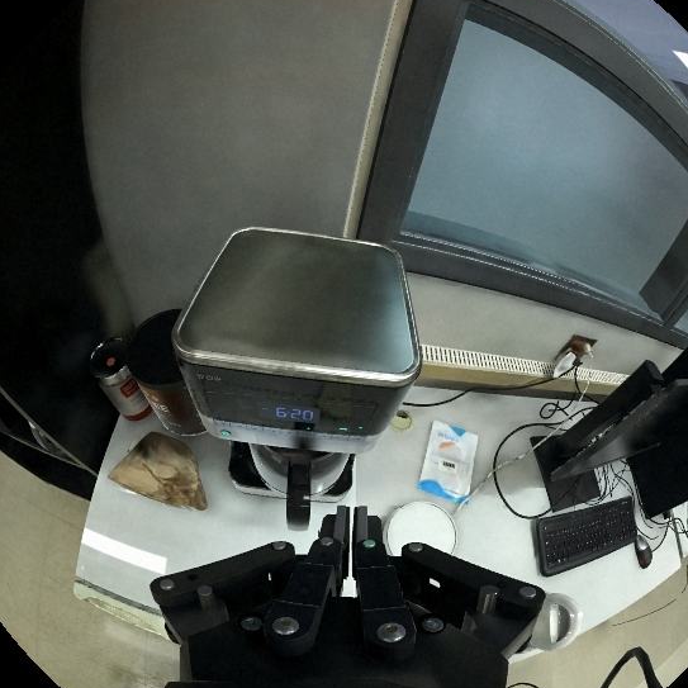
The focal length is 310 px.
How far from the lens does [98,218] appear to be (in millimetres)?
386

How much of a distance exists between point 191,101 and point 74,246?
0.910 feet

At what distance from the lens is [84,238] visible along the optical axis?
36.4 centimetres

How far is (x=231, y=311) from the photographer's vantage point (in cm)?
24.3

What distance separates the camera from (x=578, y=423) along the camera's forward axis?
663mm

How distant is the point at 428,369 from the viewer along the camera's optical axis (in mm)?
736

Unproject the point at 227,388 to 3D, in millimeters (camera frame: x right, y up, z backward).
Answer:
(-91, -34, -231)

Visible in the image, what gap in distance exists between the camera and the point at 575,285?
584 millimetres

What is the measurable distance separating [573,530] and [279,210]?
97.7cm

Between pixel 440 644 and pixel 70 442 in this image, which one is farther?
pixel 70 442

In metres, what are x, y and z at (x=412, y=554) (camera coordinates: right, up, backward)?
(0.024, -0.079, -0.097)

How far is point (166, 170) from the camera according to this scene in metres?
0.355

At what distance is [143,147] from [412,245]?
485mm

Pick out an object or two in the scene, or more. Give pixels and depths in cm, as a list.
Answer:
- black monitor (681, 397): 30.1 cm
- crumpled brown paper bag (141, 468): 39.3 cm
- black keyboard (580, 530): 55.7 cm

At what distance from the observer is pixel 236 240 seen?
31.6cm

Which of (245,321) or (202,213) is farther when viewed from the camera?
(202,213)

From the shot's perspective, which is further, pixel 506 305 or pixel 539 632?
pixel 506 305

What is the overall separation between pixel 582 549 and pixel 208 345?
0.950m
